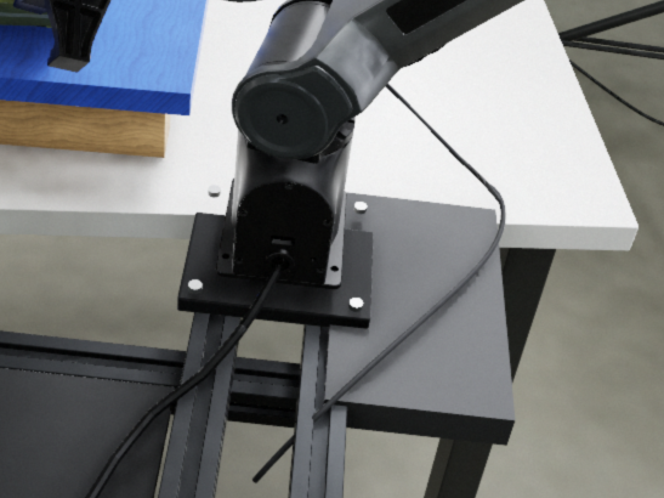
Input: Tell me the distance between the camera and point (196, 334). (in cm)
Output: 70.9 cm
Input: Tell me the distance between the camera and point (431, 435). (in cm)
Output: 69.6 cm
Input: Tell me the distance between the camera and point (480, 279). (in cm)
Output: 76.5 cm
Input: Tell me the distance between the camera and point (22, 72). (in cm)
Output: 78.3 cm
Input: Tell me the distance between the camera and point (600, 367). (in cm)
Output: 176.1 cm
Input: Tell me the distance between the camera and point (191, 350). (in cm)
Output: 69.9 cm
Input: What is the true 3D distance from point (431, 435) to point (480, 279)? (in cm)
Output: 12.3 cm
